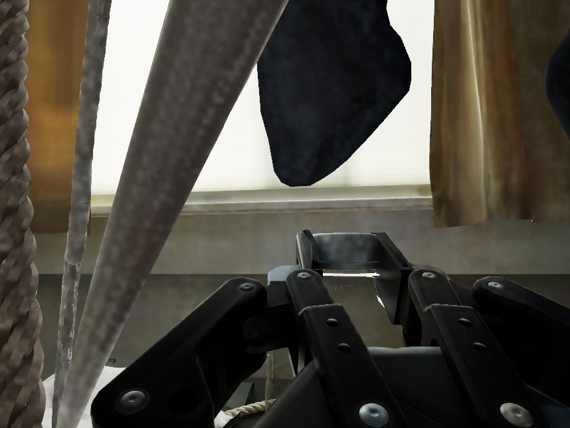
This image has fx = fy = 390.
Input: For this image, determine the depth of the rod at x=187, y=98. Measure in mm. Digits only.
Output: 26
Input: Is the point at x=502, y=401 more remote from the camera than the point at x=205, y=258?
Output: no
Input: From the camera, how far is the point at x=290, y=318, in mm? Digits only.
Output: 121
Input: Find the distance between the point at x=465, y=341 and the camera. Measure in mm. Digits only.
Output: 91
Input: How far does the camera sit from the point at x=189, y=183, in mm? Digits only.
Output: 35
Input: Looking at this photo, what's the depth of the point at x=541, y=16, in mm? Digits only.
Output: 894
